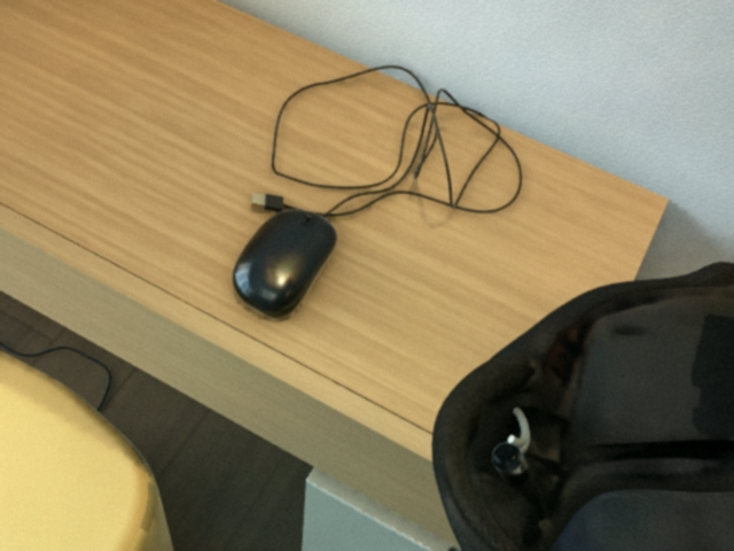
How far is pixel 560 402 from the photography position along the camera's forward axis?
0.492 meters

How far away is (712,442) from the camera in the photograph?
19.61 inches

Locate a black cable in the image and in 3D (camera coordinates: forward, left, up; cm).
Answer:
(423,125), at (76.9, -5.2, 13.8)

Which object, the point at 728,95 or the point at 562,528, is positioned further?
the point at 728,95

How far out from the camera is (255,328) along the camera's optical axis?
2.276ft

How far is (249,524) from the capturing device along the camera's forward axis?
4.624 ft

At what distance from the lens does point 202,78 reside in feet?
2.798

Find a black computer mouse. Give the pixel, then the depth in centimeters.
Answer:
(280, 289), 68.4 centimeters

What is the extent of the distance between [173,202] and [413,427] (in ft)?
0.988

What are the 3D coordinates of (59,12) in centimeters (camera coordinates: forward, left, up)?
(89.1, 32.9, 28.1)

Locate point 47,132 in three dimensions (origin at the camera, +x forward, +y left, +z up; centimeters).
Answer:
(79.5, 30.4, 13.6)

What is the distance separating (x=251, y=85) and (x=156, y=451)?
32.81 inches

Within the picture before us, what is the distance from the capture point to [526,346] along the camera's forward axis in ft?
1.702

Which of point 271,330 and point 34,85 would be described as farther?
point 34,85

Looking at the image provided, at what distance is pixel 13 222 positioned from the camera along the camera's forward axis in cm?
73.4

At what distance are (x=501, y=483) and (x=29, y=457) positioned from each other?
0.699 m

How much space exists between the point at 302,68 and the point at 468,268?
0.959ft

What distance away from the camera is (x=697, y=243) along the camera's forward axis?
0.837 m

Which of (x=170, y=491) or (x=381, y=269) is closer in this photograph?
(x=381, y=269)
